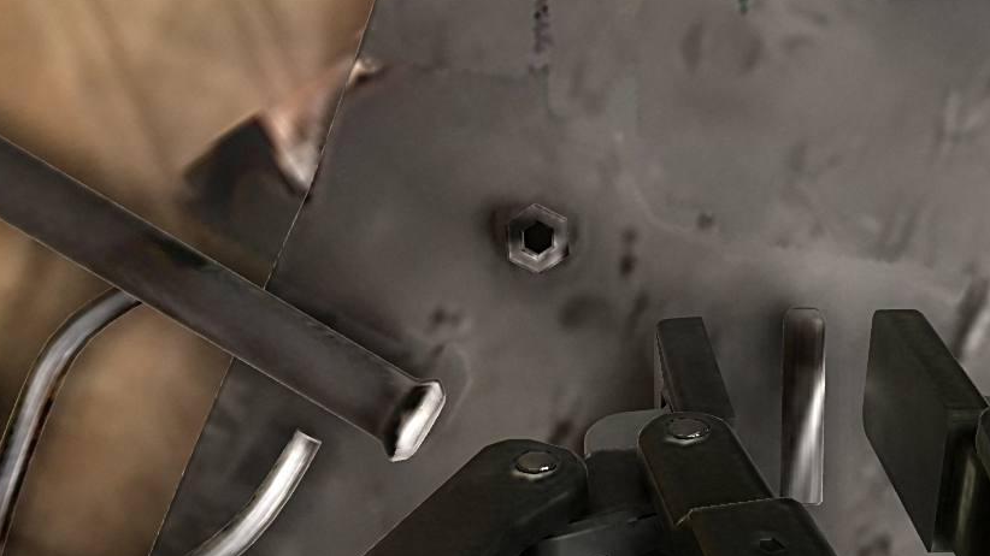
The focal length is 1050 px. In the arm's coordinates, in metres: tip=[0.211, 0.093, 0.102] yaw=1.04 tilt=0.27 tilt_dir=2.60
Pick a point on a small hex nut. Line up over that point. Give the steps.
Small hex nut: at (534, 212)
Spot straight below the gripper: (764, 353)
Gap right in the image: about -0.039 m
Gap up in the image: about 0.026 m
Image right, in the arm's axes = (cos(yaw), sin(yaw)) = (cos(1.04), sin(1.04)) = (0.506, 0.862)
Image up, in the arm's axes = (-sin(yaw), cos(yaw)) = (-0.862, 0.506)
Move = gap right * image right + gap up * image up = -0.039 * (0.506, 0.862) + 0.026 * (-0.862, 0.506) = (-0.042, -0.020) m
Target = tip + move = (0.211, 0.093) + (-0.042, -0.020) = (0.169, 0.073) m
Length of the move = sqrt((-0.042)^2 + (-0.020)^2) = 0.047 m
Already lined up (within 0.02 m)? 0.047 >= 0.02, so no
